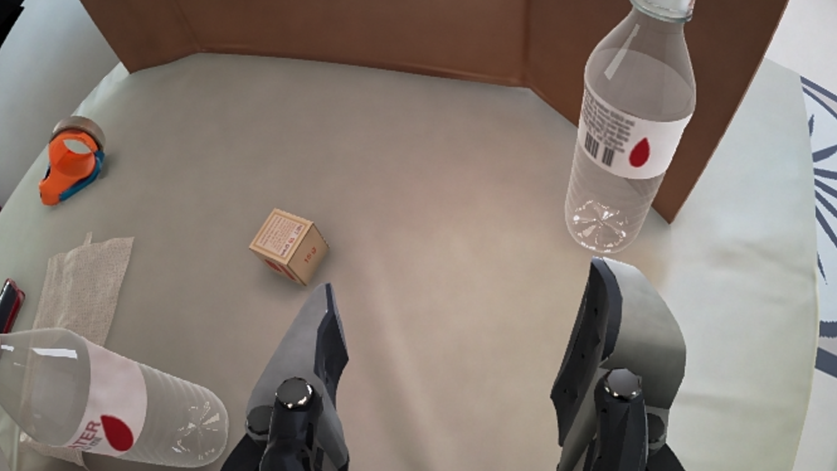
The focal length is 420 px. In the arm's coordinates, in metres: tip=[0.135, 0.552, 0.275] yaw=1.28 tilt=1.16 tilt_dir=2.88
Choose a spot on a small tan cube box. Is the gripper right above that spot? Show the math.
Small tan cube box: pixel (296, 260)
Going straight down, the gripper lands at: (475, 389)
Error right in the image ≈ -0.141 m
Error up in the image ≈ 0.094 m
Image right, in the arm's axes = (cos(yaw), sin(yaw)) = (cos(1.28), sin(1.28)) = (0.287, 0.958)
Image up, in the arm's axes = (-sin(yaw), cos(yaw)) = (-0.958, 0.287)
Move = error right * image right + error up * image up = -0.141 * (0.287, 0.958) + 0.094 * (-0.958, 0.287) = (-0.131, -0.108) m
Target = tip + move = (0.135, 0.552) + (-0.131, -0.108) = (0.004, 0.444) m
Distance to move = sqrt((-0.131)^2 + (-0.108)^2) = 0.170 m
Lined up (within 0.02 m)? 0.170 >= 0.02, so no
